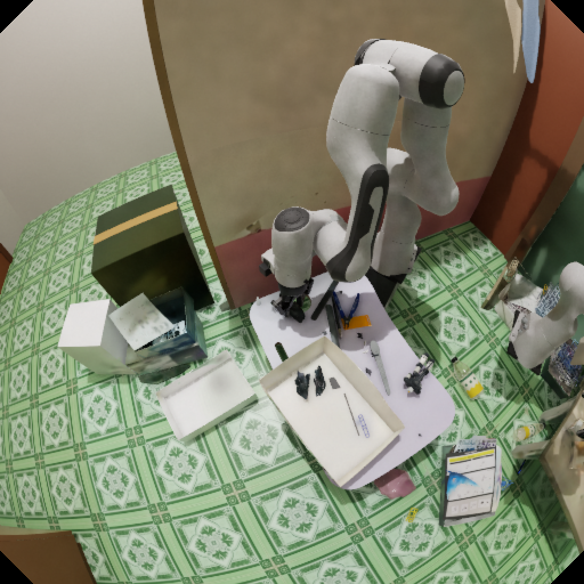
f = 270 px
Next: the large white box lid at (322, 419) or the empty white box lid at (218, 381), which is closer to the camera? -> The large white box lid
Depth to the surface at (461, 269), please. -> Around 121.2 centimeters
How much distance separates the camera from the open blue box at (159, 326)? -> Around 84.9 centimeters
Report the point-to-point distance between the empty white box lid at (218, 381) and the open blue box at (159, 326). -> Around 29.3 centimeters
